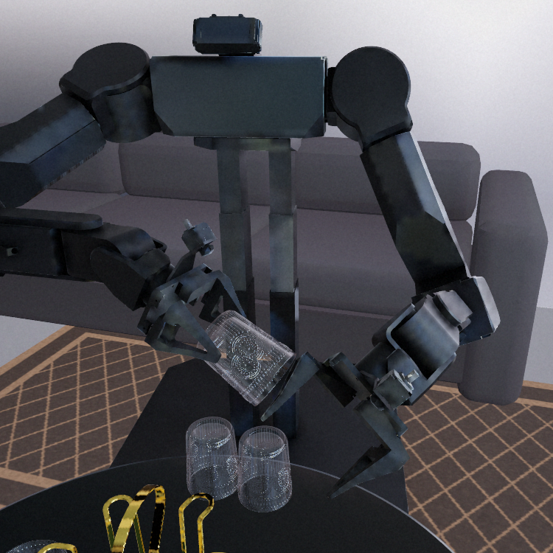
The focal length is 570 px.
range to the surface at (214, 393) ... 142.7 cm
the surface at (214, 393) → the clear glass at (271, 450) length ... 68.3 cm
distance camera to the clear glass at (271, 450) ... 76.2 cm
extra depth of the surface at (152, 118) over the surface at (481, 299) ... 18.7 cm
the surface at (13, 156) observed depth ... 83.0 cm
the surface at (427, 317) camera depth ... 58.4 cm
